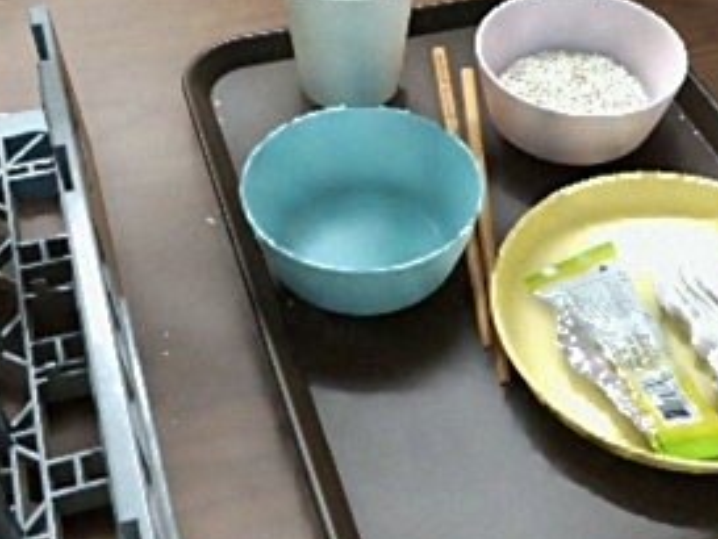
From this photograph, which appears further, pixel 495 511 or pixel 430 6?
pixel 430 6

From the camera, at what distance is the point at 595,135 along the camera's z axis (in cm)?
54.3

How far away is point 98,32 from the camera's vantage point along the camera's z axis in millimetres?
672

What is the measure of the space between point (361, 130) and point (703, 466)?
249mm

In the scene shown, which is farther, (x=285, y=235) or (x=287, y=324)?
(x=285, y=235)

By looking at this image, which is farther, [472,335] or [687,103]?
[687,103]

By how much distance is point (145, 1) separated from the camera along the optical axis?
696mm

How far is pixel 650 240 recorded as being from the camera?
1.742 feet

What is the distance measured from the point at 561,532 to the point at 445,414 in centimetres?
7.7

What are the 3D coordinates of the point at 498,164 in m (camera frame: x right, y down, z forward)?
(0.080, -0.060, 0.579)

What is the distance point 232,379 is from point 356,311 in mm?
68

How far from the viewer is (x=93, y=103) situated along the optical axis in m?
0.624

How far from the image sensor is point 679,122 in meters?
0.603

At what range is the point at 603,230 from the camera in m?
0.536

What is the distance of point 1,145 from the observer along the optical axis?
1.871 feet

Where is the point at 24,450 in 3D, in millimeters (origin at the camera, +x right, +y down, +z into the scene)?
(-142, 78, 438)

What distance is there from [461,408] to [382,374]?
0.042m
